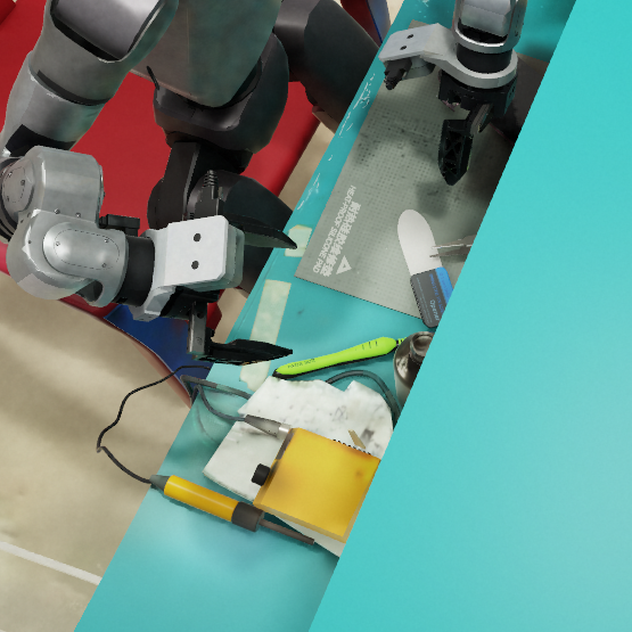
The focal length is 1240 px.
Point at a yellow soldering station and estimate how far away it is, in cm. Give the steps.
Position in the image: (300, 470)
Edges: (281, 518), (315, 433)
Size in pixels = √((315 - 281)² + (518 - 433)²) = 92 px
Physical size ≈ 8.0 cm
Depth = focal length × physical size / size in pixels = 1240 × 8.0 / 92 = 107.8 cm
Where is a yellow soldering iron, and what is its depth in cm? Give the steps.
Position in the image: (187, 489)
Edges: (150, 477), (313, 543)
Size in pixels = √((313 - 150)² + (543 - 477)²) = 176 px
Physical size ≈ 16.1 cm
Depth = focal length × physical size / size in pixels = 1240 × 16.1 / 176 = 113.4 cm
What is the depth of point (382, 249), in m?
1.23
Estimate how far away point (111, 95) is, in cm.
93.9
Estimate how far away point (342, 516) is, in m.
1.07
